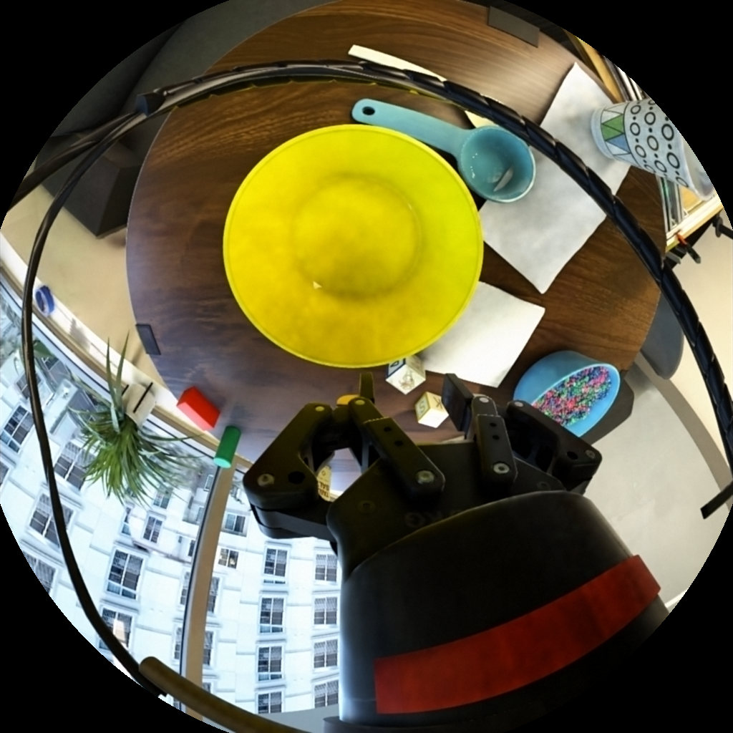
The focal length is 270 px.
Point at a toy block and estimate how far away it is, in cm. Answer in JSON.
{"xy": [424, 409], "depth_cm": 32.4}
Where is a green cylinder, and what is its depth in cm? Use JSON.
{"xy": [221, 453], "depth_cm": 34.3}
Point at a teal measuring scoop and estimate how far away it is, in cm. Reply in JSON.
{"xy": [489, 154], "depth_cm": 15.6}
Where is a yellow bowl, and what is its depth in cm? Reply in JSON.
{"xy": [348, 245], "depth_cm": 21.4}
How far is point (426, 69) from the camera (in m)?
0.11
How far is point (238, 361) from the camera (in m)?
0.30
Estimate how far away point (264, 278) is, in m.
0.19
